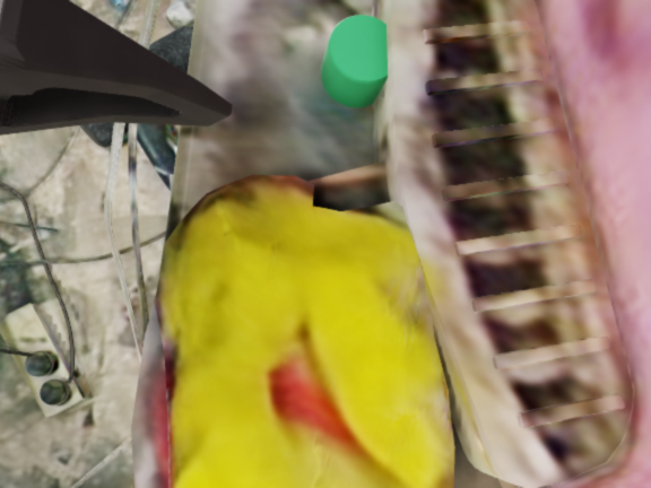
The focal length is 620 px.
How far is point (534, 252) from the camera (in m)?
0.23
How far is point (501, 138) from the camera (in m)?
0.23
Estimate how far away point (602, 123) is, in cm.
22.2
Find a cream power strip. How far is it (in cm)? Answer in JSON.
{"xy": [27, 324], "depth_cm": 88.0}
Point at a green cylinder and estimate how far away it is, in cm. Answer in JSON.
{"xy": [352, 71], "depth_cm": 23.6}
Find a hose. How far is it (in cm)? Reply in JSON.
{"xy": [115, 162], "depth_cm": 71.0}
